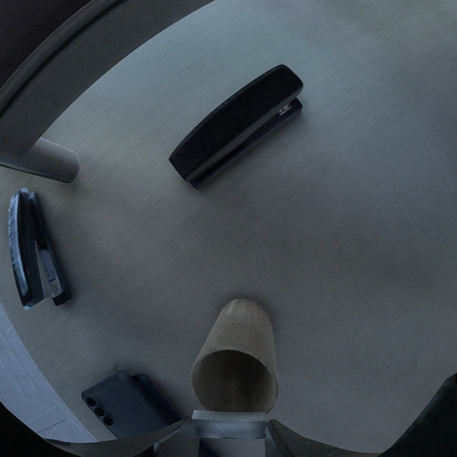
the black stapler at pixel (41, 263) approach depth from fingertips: 132 mm
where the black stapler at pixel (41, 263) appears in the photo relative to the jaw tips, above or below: above
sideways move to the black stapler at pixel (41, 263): 198 mm to the left
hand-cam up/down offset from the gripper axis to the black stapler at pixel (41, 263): 18 mm up
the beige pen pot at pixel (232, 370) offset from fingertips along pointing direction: 84 mm
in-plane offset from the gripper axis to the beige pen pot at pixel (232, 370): 2 mm to the left, 45 mm down
